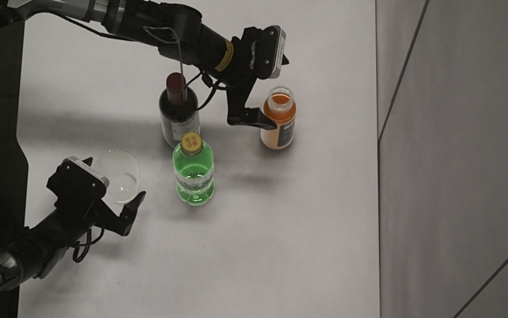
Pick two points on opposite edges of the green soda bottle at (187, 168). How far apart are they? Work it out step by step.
Real size ≈ 6.1 cm
Endpoints: (173, 169), (213, 167)
Size in the image = √((213 − 173)² + (169 − 167)²) = 40 px
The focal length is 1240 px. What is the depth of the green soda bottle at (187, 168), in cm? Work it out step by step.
Distance from the camera = focal length × real size ÷ size in the image = 1240 × 6.1 ÷ 40 = 189.1 cm
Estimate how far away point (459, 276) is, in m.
1.324
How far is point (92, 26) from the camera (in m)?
2.126
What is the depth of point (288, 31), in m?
2.129
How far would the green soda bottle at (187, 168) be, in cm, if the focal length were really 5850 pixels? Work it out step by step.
Distance from the camera = focal length × real size ÷ size in the image = 5850 × 6.1 ÷ 40 = 892.1 cm
